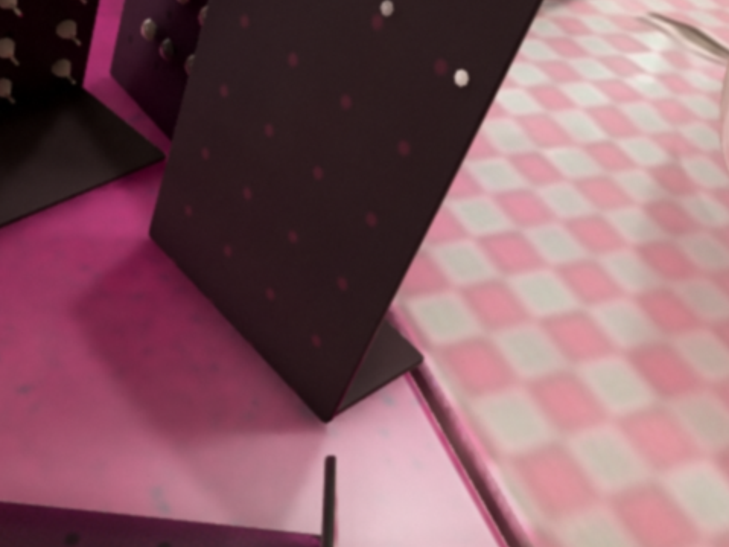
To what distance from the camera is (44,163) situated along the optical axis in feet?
0.61

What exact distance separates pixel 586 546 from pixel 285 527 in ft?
0.18

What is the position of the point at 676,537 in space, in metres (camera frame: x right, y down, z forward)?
(0.060, 0.051, 0.152)

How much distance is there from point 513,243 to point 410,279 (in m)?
0.04

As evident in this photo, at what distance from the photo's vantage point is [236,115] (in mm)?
149

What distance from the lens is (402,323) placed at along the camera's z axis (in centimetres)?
17.7

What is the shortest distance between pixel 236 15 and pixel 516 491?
0.10m

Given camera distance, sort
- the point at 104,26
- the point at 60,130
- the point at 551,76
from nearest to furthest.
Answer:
the point at 60,130 < the point at 104,26 < the point at 551,76

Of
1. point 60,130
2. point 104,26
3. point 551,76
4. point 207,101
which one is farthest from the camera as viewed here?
point 551,76

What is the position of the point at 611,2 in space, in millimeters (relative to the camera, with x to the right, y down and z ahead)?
(106, -117, 334)

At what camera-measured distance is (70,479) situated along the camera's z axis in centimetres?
13.5

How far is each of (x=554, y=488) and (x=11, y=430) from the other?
10.2 cm

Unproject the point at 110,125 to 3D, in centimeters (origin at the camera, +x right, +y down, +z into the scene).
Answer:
(-6.5, -3.8, 20.0)

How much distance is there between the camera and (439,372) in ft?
0.56

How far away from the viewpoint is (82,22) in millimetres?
188

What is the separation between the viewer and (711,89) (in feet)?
0.97

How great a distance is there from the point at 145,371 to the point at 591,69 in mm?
205

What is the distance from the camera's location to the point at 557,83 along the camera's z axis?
0.894ft

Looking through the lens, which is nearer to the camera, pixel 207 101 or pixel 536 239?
pixel 207 101

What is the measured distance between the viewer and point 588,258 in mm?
207

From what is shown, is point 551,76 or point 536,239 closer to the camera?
point 536,239

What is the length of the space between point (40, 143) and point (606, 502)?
151 millimetres
